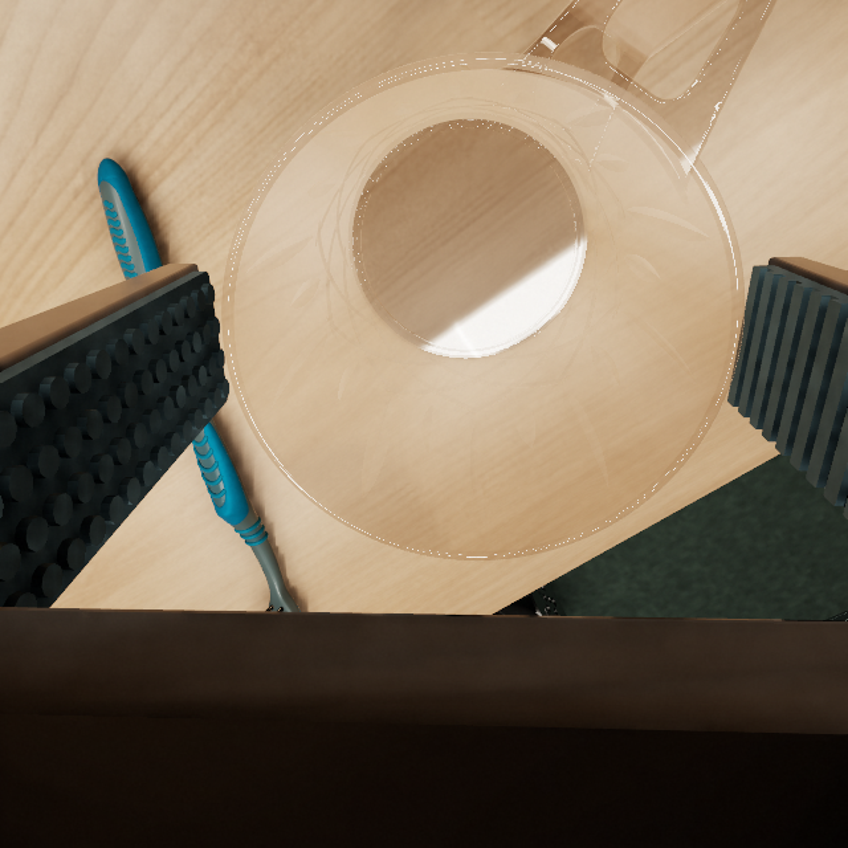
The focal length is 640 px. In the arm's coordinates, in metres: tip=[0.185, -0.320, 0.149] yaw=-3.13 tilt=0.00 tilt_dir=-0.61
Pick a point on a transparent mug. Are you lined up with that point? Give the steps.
Transparent mug: pixel (543, 259)
Where the gripper would land: (467, 247)
Error right in the picture ≈ 0.022 m
Error up in the picture ≈ -0.003 m
Picture right, in the arm's axes = (cos(yaw), sin(yaw)) = (cos(-3.13), sin(-3.13)) = (-1.000, -0.012)
Picture up, in the arm's axes = (-sin(yaw), cos(yaw)) = (0.012, -1.000)
Move = error right × picture right + error up × picture up = 0.022 × (-1.000, -0.012) + (-0.003) × (0.012, -1.000) = (-0.022, 0.003) m
New position = tip + move = (0.185, -0.320) + (-0.022, 0.003) = (0.163, -0.317) m
Length of the move = √((-0.022)² + 0.003²) = 0.022 m
Lined up (within 0.02 m)? 0.022 ≥ 0.02, so no
